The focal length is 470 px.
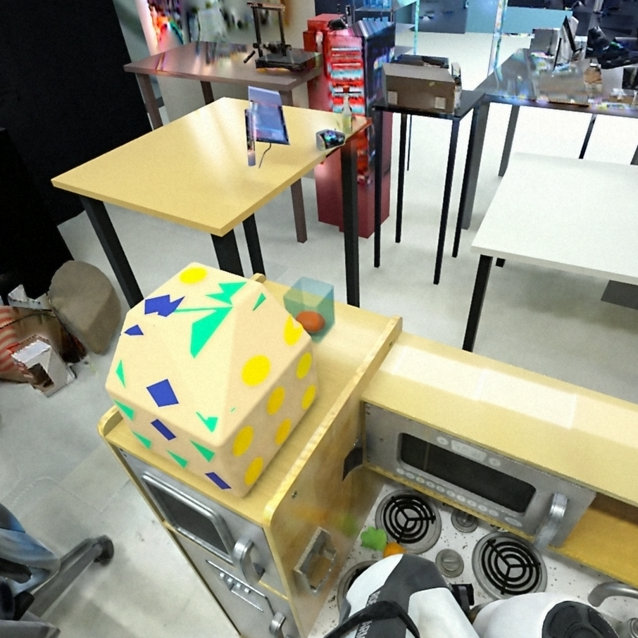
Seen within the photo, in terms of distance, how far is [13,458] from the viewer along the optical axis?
1817 mm

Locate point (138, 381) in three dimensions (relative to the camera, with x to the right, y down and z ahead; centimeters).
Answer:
(-20.0, 6.9, 51.8)

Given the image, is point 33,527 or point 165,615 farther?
point 33,527

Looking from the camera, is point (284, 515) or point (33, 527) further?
point (33, 527)

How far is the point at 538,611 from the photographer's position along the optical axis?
0.34 metres

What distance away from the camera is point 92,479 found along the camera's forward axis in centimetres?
172.0

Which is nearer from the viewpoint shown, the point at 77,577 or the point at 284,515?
the point at 284,515

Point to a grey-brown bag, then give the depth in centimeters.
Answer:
[101,316], 215.5 centimeters

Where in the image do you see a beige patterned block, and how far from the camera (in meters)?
(198, 351), 0.504 meters

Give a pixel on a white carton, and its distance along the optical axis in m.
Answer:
(41,373), 1.979 m

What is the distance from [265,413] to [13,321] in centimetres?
181.7

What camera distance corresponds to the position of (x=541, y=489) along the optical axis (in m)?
0.59

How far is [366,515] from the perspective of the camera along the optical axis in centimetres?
94.3

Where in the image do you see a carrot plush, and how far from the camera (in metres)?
(372, 536), 0.922 metres

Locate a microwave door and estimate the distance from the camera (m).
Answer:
[541, 503], 0.612 m

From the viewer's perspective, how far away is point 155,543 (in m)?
1.52

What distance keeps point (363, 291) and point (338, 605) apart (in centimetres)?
174.8

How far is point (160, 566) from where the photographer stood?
146.6 cm

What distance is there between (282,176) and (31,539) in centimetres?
109.7

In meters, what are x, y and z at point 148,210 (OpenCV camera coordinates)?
(-0.467, -0.295, 1.296)

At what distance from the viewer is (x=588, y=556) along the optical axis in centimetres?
64.6

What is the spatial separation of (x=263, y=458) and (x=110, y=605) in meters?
1.23
